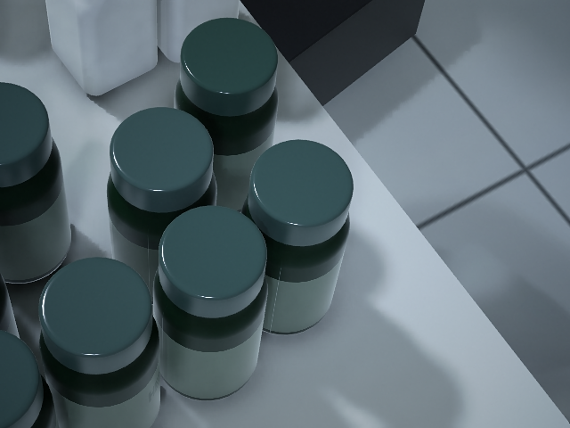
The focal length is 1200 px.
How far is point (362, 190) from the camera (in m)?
0.627
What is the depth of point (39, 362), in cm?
56.3
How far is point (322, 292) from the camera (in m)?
0.550
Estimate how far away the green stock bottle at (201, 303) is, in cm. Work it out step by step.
Actual size ≈ 4.8 cm
Edges: (153, 303), (266, 303)
Size in pixels = 266 - 153 = 113 px
Depth = focal length × actual size / size in pixels = 1200 × 4.8 / 113 = 51.0 cm
